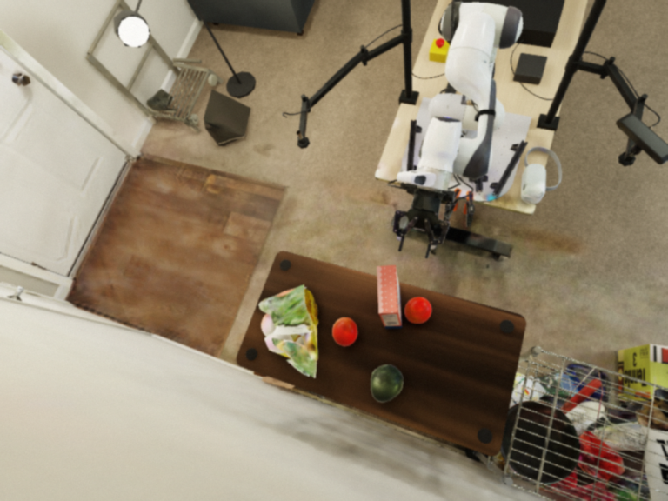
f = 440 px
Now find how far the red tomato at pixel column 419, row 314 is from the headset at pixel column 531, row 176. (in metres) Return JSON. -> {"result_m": 1.07}
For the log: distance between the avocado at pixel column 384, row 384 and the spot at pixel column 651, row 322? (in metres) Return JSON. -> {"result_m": 1.93}
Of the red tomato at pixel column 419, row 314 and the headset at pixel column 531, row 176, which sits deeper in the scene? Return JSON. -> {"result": "headset"}
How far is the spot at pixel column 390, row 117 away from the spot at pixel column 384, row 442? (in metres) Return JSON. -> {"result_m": 2.01}
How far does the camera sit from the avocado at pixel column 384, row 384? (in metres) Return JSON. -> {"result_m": 0.90}
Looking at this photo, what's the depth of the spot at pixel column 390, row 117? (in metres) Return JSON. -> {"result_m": 2.83}
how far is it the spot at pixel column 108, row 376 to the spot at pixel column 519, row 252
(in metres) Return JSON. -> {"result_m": 2.08}
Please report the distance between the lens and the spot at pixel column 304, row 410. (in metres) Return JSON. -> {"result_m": 1.64}
